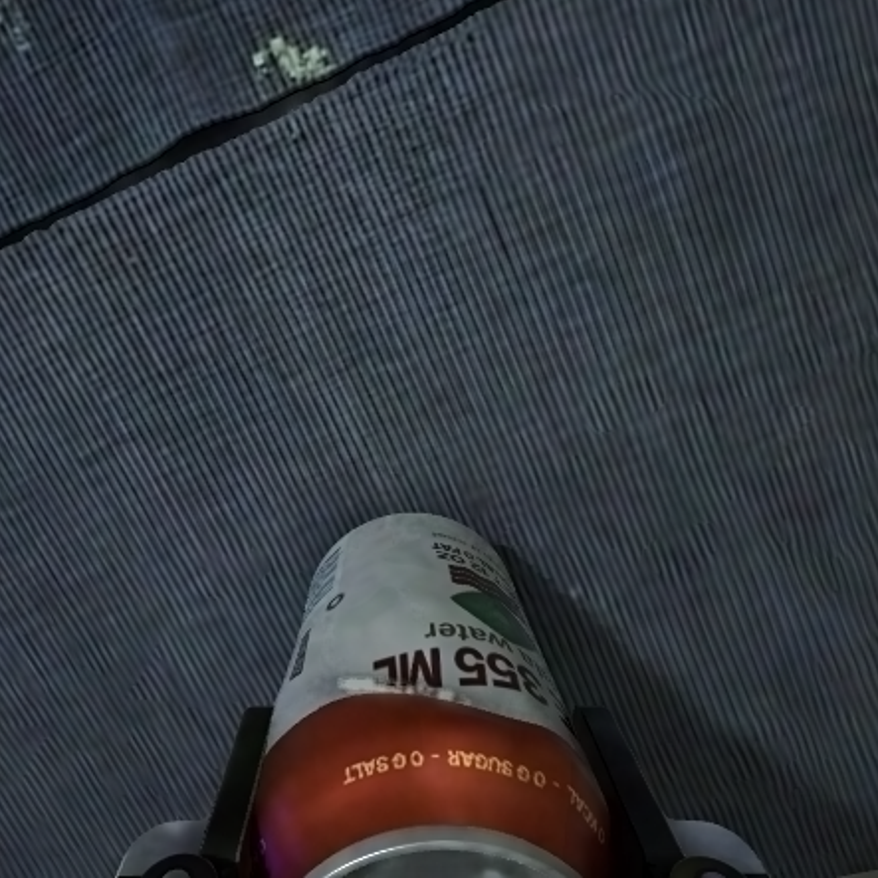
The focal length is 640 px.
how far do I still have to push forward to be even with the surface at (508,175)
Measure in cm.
8 cm in the pointing direction.
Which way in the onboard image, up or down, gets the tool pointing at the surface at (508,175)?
Up from the camera's view.
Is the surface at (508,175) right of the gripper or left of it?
Looks like right.
